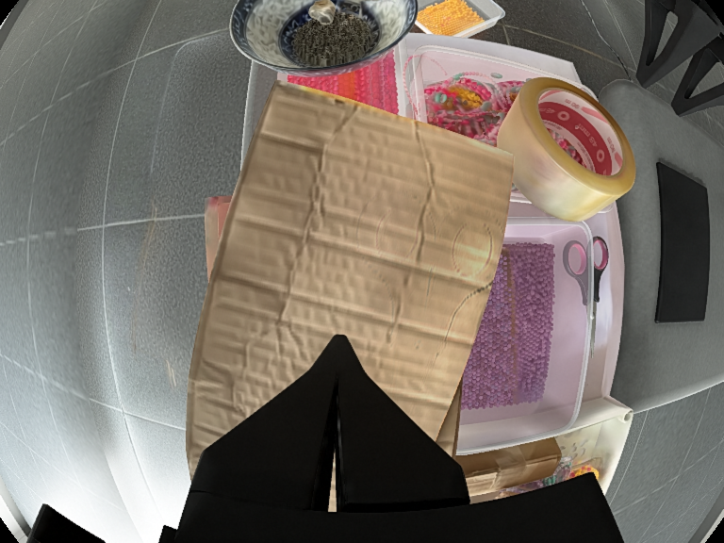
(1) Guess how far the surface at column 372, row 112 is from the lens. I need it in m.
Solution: 0.120
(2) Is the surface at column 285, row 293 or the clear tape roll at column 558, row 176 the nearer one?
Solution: surface at column 285, row 293
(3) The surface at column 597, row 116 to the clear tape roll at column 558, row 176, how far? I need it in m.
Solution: 0.088
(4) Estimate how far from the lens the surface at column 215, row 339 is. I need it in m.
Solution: 0.122
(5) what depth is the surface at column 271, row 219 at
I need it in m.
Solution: 0.119
